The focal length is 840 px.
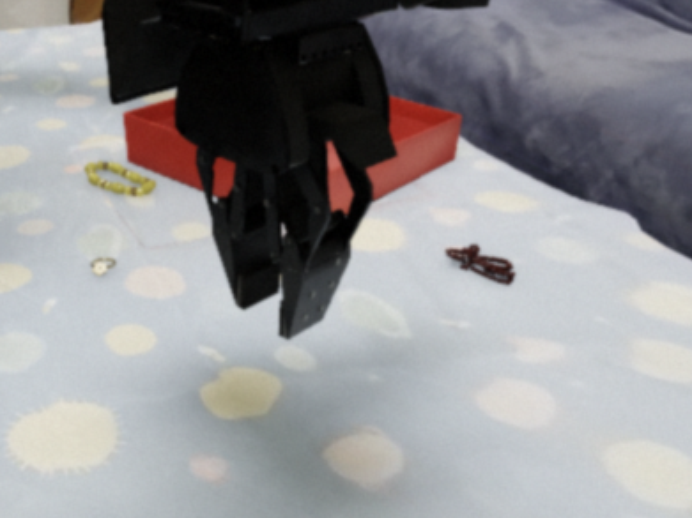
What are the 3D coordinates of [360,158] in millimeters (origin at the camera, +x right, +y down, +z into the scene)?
(5, -41, 347)

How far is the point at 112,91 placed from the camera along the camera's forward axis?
393 millimetres

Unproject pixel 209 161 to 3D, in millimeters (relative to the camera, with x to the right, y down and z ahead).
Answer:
(-66, -47, 404)

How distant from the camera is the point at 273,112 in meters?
0.336

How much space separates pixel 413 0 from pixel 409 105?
55.4cm

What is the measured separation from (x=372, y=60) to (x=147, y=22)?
10.0cm

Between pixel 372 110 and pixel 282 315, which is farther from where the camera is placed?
pixel 282 315

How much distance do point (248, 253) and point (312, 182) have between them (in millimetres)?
80

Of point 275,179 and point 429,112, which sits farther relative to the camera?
point 429,112

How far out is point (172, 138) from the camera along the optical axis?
781 mm

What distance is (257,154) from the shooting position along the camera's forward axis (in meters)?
0.351

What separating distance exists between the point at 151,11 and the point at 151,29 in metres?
0.018

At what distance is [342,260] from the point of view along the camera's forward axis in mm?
406

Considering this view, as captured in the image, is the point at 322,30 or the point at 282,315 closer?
the point at 322,30

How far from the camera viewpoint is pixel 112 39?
1.246 ft

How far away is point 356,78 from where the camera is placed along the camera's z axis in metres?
0.372

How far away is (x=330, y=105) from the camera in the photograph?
369 mm
